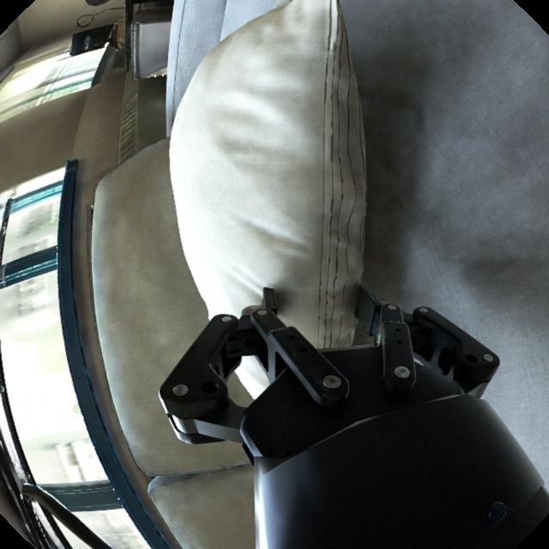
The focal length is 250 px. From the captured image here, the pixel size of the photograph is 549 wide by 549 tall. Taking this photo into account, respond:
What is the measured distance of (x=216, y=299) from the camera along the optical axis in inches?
8.91

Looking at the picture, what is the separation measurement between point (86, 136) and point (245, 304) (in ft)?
5.600

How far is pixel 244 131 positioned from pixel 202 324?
42.0 centimetres

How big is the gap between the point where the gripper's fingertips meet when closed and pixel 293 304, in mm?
24

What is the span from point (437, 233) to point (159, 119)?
4.652 feet

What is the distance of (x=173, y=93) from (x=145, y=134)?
2.121ft

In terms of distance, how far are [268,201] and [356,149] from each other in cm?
5.1

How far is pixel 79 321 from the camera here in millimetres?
774

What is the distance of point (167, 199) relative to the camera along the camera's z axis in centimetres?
54.4

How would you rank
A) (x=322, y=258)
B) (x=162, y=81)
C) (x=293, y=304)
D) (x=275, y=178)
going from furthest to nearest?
(x=162, y=81)
(x=293, y=304)
(x=322, y=258)
(x=275, y=178)

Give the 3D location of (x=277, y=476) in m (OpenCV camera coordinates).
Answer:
(0.001, 0.044, 0.042)

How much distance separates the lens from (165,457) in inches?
16.31

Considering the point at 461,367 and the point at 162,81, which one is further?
the point at 162,81

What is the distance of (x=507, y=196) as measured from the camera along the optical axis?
8.4cm

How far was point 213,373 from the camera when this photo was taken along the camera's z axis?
0.081 metres

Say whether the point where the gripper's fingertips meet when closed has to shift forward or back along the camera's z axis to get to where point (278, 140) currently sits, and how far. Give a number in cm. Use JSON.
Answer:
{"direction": "back", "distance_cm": 7.3}

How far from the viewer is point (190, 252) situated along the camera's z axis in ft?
0.742

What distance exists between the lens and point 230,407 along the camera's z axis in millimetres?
77

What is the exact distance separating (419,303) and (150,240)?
0.539 metres

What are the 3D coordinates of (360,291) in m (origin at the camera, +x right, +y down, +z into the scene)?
(0.056, 0.011, 0.155)

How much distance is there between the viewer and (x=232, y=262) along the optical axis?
164mm

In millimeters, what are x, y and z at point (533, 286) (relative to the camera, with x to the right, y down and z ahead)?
(133, 6, 79)

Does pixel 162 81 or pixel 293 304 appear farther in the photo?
pixel 162 81

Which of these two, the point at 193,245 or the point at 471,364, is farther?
the point at 193,245

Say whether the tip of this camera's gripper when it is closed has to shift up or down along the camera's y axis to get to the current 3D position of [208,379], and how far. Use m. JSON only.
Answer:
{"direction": "down", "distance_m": 0.023}

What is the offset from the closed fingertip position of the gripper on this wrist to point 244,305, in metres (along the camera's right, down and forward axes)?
(-0.048, 0.009, 0.003)

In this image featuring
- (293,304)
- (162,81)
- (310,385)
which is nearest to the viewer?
(310,385)
